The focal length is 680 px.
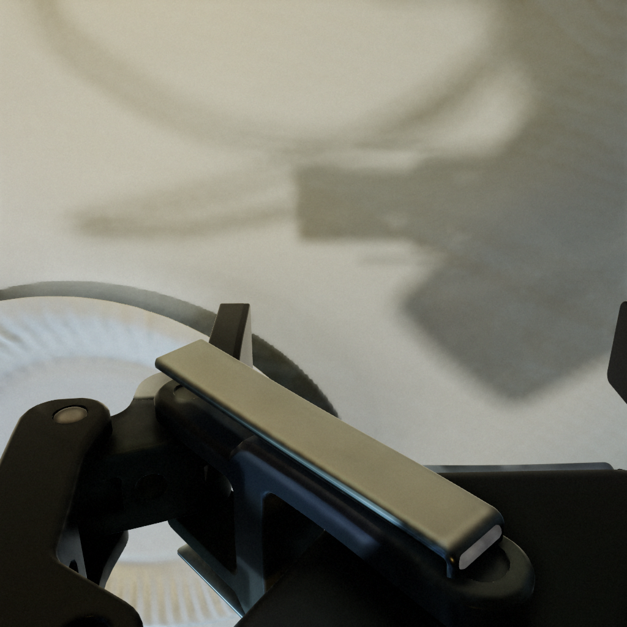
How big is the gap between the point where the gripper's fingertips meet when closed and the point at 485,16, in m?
0.11

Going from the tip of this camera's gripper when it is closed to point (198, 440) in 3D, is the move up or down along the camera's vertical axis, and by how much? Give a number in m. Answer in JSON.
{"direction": "down", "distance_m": 0.018}

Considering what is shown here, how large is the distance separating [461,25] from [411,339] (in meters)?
0.13

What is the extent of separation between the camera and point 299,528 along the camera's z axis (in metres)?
0.10

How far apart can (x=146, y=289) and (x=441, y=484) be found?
0.22 m

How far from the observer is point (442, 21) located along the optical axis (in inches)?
8.56

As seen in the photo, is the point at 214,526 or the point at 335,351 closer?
the point at 214,526

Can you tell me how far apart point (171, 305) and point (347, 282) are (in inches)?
2.91

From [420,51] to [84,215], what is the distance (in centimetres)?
13.7

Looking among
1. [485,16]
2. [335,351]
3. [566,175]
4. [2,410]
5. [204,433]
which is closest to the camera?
[204,433]

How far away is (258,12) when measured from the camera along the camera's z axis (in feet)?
0.71

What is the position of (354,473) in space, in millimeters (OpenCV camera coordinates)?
(5, 19, 82)

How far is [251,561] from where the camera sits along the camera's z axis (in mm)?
100

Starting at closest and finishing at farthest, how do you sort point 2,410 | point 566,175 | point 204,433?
point 204,433 → point 566,175 → point 2,410

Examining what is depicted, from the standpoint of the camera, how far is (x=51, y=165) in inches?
9.77

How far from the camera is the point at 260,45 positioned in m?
0.22

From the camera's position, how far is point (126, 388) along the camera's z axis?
30.6cm

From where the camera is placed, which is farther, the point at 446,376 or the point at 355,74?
the point at 446,376

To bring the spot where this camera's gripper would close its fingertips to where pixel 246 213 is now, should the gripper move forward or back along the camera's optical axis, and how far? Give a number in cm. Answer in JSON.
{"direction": "forward", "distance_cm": 8.5}

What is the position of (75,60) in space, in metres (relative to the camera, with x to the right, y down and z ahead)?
(-0.079, -0.084, 0.227)

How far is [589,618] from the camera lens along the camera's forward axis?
74 millimetres

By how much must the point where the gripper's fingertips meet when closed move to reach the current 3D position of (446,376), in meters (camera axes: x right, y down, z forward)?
(0.031, 0.027, 0.130)

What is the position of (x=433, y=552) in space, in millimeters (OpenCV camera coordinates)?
(13, 25, 72)

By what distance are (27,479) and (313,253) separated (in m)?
0.18

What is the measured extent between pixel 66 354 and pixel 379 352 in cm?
13.6

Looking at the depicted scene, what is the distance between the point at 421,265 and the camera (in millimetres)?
270

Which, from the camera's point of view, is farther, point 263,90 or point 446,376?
point 446,376
